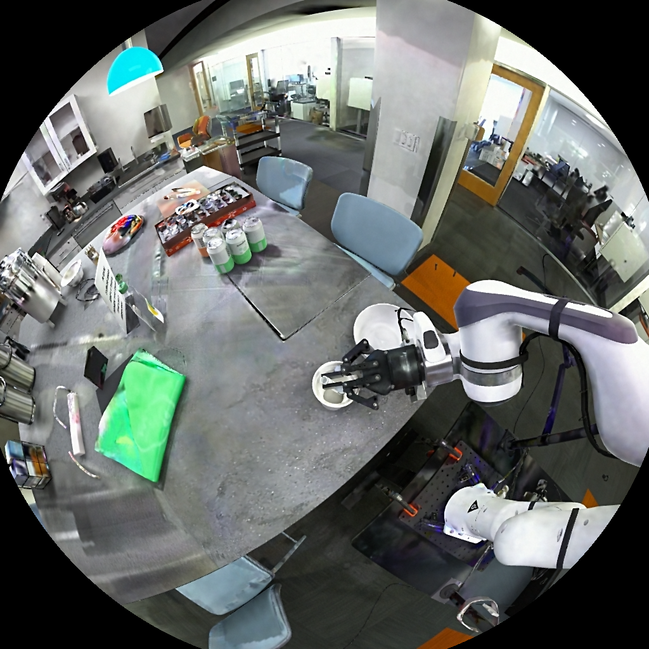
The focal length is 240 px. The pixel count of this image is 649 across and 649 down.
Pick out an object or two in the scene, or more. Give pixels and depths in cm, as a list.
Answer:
- green folded cloth (150, 394): 52.1 cm
- green can (219, 249): 65.8 cm
- steel coffee urn (56, 293): 62.8 cm

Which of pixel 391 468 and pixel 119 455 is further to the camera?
pixel 391 468

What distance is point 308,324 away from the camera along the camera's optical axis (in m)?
0.666

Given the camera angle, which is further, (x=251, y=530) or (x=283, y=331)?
(x=283, y=331)

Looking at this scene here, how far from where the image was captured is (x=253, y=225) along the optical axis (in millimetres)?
698

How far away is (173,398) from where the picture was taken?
535 millimetres

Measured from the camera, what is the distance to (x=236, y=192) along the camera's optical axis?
90.1cm

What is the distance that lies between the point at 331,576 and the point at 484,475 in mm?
1285

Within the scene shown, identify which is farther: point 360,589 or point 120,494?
point 360,589

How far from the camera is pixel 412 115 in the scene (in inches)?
40.35

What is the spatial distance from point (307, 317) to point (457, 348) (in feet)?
1.395

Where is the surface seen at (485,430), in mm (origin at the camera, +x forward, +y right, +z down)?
(616, 538, 354)

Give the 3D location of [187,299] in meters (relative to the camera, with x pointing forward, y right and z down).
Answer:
(0.706, -0.459, -0.084)

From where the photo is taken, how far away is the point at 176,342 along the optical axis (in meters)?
0.634

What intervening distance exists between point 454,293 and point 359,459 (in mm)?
1892

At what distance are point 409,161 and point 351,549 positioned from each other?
2.588 m

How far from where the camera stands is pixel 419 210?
1.522 meters

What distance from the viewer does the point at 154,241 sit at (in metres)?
0.860
